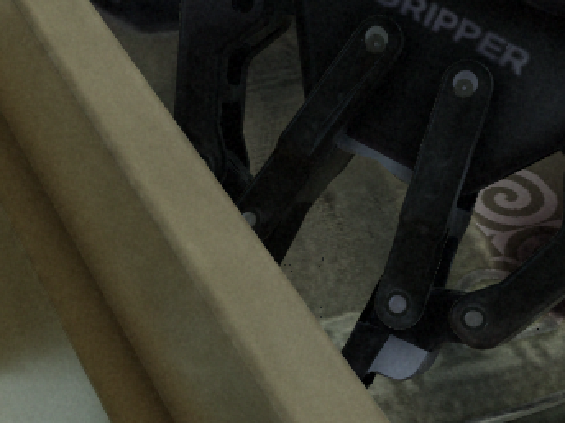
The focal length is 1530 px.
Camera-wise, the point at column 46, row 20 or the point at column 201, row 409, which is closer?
the point at column 201, row 409
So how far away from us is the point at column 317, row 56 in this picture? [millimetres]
approx. 391 millimeters
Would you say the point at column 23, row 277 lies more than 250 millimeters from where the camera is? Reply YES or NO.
YES
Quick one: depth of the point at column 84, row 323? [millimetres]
approx. 366 millimeters
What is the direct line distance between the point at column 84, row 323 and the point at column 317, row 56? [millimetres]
approx. 91 millimeters
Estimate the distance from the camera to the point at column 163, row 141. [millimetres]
approx. 345 millimeters
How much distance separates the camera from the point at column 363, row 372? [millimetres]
approx. 389 millimeters
